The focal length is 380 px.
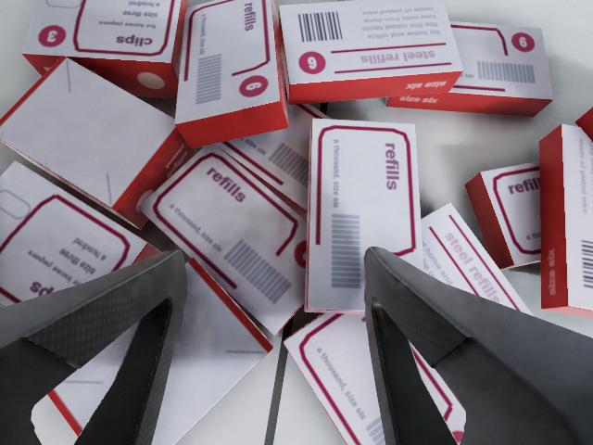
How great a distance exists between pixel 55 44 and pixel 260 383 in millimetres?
144

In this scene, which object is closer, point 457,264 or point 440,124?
point 457,264

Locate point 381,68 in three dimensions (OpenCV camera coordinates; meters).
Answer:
(0.031, -0.057, 0.140)

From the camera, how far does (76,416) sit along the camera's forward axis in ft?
0.346

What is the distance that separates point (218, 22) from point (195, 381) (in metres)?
0.130

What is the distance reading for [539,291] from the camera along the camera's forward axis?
0.475ft

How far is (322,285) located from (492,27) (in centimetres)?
13.7

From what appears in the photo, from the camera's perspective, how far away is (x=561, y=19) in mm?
184

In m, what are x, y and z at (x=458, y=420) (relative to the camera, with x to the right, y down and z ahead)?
(0.050, 0.061, 0.118)

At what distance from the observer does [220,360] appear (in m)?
0.111

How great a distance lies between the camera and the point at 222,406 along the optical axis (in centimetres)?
12.8

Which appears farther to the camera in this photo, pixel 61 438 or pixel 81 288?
pixel 61 438

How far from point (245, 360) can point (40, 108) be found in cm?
11.1

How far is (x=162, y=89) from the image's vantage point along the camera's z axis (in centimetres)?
15.6

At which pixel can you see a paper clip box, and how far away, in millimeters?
(82,133), 131 millimeters

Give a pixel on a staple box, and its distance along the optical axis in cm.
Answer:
(500, 196), 14.1 cm

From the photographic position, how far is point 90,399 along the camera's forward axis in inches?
4.21

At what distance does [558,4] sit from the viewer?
0.187 metres

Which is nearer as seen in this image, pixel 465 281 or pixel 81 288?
pixel 81 288
